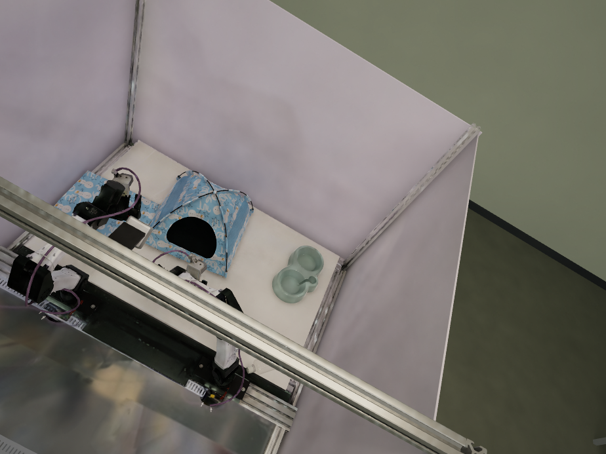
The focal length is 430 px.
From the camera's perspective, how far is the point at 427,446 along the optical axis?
2.254 ft

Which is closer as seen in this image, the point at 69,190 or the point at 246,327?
the point at 246,327

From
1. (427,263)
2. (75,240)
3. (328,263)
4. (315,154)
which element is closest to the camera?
(75,240)

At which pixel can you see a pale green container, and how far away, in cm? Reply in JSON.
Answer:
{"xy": [300, 278], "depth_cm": 192.2}

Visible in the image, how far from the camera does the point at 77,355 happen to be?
1.453 meters

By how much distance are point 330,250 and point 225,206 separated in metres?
0.636

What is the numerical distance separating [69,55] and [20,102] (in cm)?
21.5

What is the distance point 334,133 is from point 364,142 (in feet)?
0.403

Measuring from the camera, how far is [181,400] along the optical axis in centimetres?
149.7

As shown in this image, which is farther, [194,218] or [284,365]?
[194,218]

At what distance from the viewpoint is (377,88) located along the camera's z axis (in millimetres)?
1461

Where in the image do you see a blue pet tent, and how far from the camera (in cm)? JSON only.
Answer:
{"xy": [192, 228], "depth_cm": 187.1}

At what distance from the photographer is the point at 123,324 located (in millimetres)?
1564

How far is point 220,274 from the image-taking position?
1.803m

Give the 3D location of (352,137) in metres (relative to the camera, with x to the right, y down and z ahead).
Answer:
(0.188, -0.338, 1.633)

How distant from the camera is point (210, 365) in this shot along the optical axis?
157.6 cm

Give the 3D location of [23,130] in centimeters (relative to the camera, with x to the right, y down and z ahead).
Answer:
(-86.0, -29.9, 133.1)

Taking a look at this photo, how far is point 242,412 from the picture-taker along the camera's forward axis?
5.091ft

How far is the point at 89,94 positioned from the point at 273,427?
137.9cm
